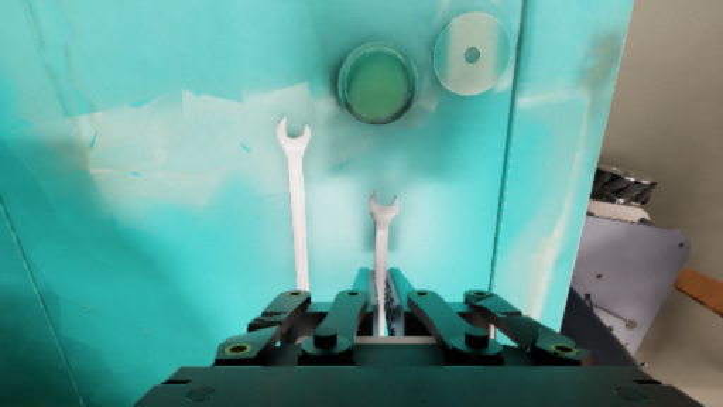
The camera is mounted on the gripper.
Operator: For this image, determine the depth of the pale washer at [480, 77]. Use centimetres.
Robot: The pale washer at [480, 77] sits about 19.1 cm away.
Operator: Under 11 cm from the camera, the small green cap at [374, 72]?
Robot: No
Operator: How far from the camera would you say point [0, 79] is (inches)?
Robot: That's 7.7 in.
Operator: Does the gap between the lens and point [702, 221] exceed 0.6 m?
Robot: Yes
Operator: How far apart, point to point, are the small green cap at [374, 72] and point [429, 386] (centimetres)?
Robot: Roughly 14.3 cm in a straight line.
